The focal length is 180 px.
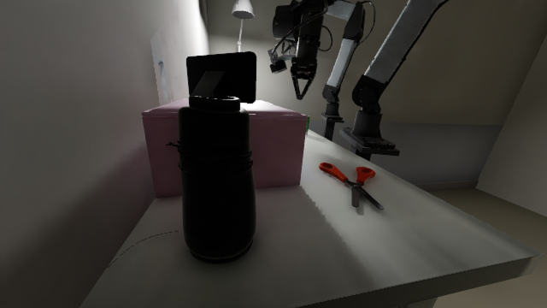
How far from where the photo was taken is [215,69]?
1.026 ft

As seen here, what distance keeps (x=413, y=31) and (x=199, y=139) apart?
50.2 centimetres

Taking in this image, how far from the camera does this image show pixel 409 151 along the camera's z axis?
5.570ft

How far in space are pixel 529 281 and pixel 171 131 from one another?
1878 mm

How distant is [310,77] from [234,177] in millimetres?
457

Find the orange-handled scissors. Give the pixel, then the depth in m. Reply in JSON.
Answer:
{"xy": [355, 186], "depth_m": 0.243}

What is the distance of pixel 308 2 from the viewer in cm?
42.7

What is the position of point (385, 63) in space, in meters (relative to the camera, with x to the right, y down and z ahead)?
(0.254, -0.205, 0.412)

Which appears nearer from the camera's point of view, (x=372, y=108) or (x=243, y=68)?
(x=243, y=68)

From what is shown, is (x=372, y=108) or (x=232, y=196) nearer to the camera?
(x=232, y=196)

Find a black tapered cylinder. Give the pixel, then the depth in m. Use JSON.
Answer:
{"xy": [207, 138], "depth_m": 0.103}

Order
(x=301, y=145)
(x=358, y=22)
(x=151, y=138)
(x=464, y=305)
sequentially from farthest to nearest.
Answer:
(x=464, y=305) > (x=358, y=22) > (x=301, y=145) > (x=151, y=138)

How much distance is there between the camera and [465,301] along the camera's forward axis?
880 millimetres

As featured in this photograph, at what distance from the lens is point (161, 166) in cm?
19.1

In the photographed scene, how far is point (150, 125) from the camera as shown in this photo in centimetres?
17.6

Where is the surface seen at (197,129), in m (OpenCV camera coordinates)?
(-0.044, -0.014, 0.103)

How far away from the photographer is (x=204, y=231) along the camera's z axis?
11.9cm

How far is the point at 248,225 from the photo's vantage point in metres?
0.131

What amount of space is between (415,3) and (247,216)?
20.56 inches
